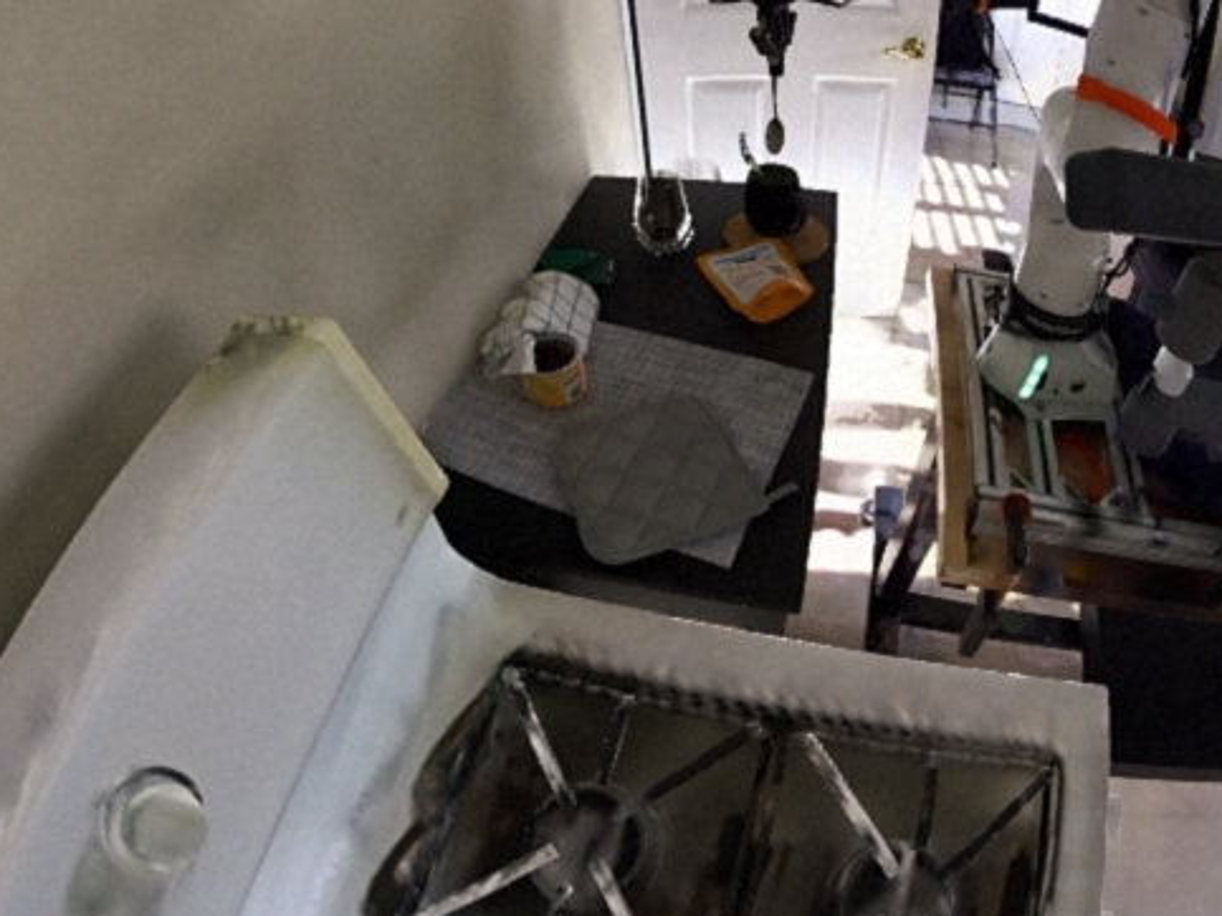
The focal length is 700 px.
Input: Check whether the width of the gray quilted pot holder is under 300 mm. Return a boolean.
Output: True
